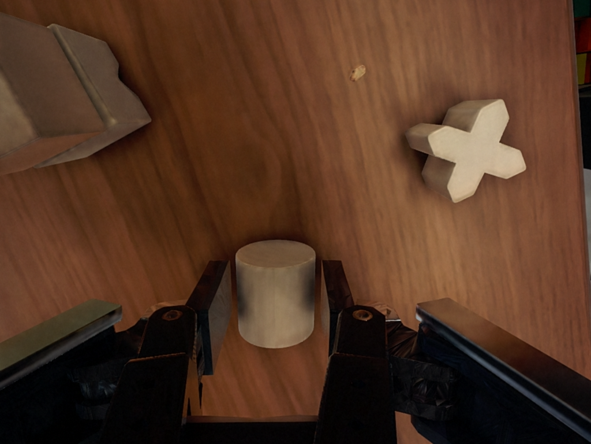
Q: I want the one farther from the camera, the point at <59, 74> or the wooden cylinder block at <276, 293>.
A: wooden cylinder block at <276, 293>
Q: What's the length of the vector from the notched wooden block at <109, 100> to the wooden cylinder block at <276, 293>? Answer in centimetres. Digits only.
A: 8
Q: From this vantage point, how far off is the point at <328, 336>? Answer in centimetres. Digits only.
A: 11
